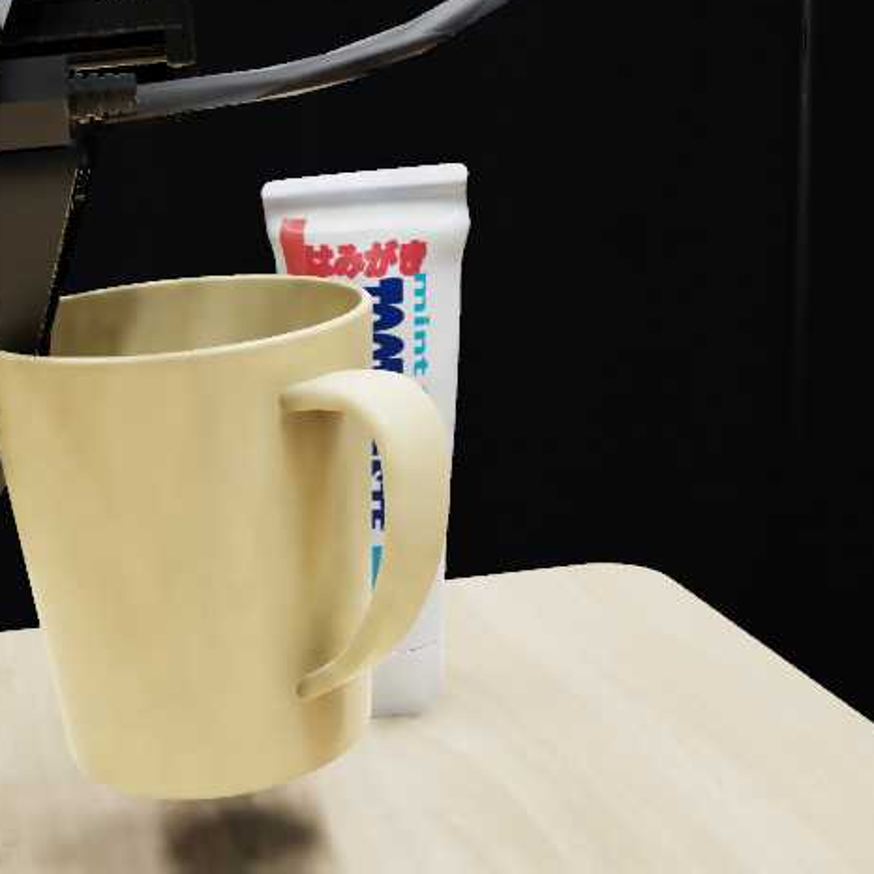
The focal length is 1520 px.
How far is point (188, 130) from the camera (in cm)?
127.7
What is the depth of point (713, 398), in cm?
138.1
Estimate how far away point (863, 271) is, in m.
1.404
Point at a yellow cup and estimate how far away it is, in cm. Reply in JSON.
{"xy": [139, 441], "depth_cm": 29.8}
